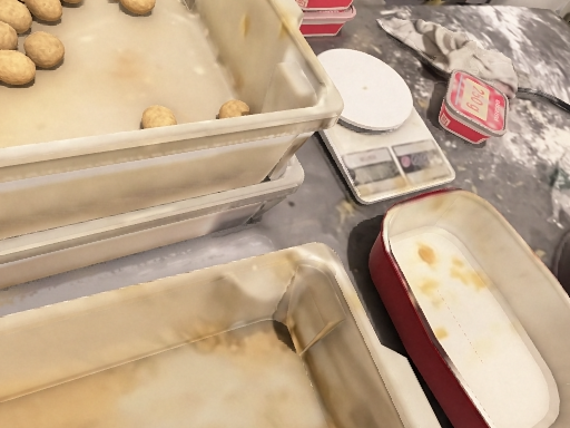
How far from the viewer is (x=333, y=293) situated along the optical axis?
0.945 feet

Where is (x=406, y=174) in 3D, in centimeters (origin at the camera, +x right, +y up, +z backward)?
(14.6, 4.7, -47.7)

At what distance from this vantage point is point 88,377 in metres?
0.290

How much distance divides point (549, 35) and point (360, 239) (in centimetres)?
74.7

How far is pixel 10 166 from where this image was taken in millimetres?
183

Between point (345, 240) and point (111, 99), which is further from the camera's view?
point (345, 240)

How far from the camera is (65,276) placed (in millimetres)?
330

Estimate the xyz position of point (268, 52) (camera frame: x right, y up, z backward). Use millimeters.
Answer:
(-13, 130, -321)

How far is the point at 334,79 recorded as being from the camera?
0.502m

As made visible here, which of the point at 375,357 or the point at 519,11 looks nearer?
the point at 375,357

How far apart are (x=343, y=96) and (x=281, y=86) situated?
0.737 feet

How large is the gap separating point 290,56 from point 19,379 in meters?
0.289

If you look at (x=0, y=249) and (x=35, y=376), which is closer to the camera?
(x=0, y=249)

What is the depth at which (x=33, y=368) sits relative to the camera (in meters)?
0.254

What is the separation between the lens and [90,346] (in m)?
0.262

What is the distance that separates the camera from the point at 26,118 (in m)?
0.308

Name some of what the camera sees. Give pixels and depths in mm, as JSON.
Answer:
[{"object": "white tray", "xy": [149, 233], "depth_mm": 320}, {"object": "white kitchen scale", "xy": [405, 154], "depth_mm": 493}, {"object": "breaded ball", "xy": [13, 61], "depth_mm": 302}]

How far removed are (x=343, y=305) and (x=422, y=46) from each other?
20.97 inches
